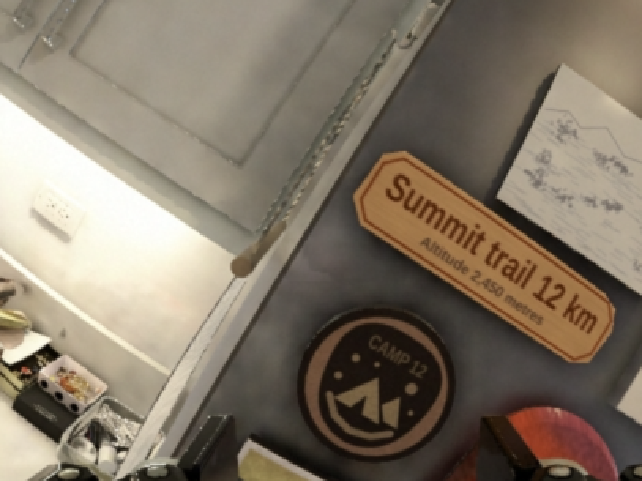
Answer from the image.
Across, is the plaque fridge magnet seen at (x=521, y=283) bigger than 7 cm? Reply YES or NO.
NO
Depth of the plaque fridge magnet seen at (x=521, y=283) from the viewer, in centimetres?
18.0 cm
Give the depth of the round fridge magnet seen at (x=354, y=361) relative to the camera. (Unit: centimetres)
18.0 cm
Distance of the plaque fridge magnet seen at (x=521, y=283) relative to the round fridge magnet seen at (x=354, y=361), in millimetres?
68 mm
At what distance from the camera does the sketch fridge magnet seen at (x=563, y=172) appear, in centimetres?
18.4 cm
